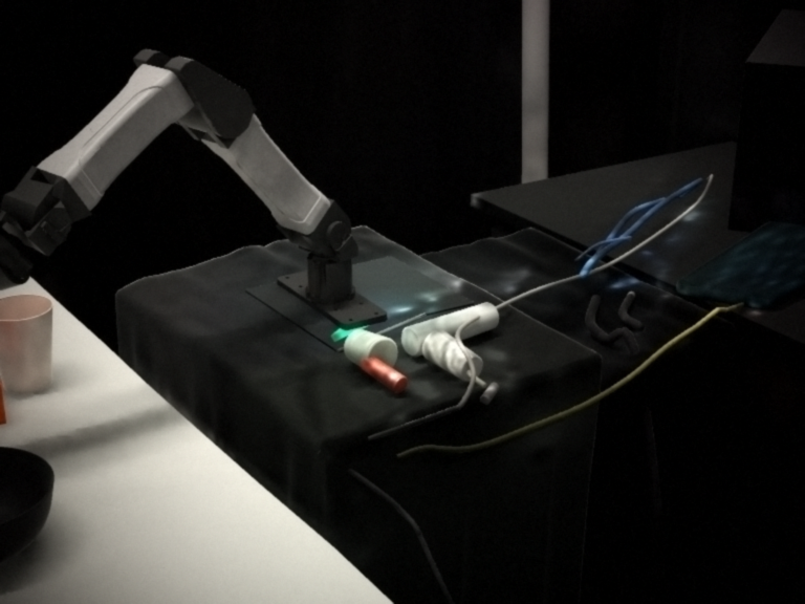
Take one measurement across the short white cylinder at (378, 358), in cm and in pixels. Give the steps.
Actual span ≈ 5.3 cm
Opposite edges: (368, 373), (392, 339)
Span in pixels = √((392 − 368)² + (373 − 339)²) = 42 px
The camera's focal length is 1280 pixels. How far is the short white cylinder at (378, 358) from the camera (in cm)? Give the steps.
Depth = focal length × actual span / span in pixels = 1280 × 5.3 / 42 = 161.5 cm
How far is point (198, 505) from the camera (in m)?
1.391
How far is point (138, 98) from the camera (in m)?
1.445
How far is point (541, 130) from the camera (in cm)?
281.1
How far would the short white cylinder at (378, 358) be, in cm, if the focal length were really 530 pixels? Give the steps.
Depth = focal length × actual span / span in pixels = 530 × 5.3 / 42 = 66.9 cm
